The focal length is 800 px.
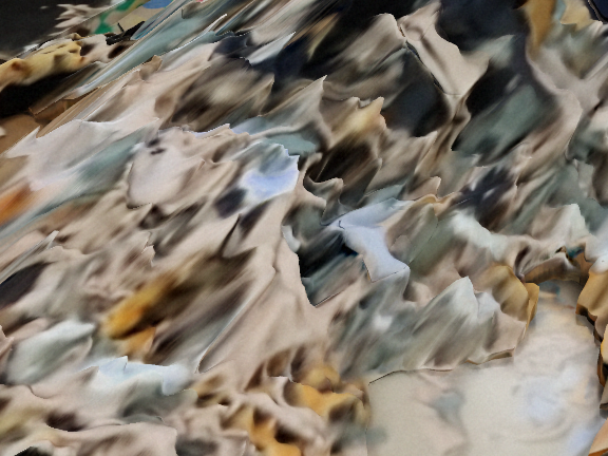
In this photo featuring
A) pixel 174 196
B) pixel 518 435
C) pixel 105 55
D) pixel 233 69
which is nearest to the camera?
pixel 518 435

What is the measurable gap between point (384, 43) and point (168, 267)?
21.2cm

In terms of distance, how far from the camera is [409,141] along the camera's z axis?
0.54 meters

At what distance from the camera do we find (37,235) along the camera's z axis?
56.5 centimetres

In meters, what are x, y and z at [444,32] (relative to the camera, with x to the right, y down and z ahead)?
(0.099, -0.137, 0.560)

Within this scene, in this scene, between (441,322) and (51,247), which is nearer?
(441,322)

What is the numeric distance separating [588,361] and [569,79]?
19.1 cm

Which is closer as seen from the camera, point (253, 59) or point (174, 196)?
point (174, 196)

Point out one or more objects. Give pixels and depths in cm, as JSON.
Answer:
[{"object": "pale blue scrap", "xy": [394, 247], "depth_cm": 52.0}]

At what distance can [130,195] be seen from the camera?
54.8 centimetres

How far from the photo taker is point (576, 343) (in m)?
0.49

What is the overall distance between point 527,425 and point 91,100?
1.368ft

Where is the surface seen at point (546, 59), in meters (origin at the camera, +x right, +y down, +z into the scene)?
(0.166, -0.116, 0.545)

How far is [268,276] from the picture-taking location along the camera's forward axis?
1.574 ft

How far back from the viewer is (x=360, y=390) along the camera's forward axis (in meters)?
0.49

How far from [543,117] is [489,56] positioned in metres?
0.06

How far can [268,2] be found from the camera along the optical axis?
0.61 meters

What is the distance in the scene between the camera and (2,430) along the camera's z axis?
48.3cm
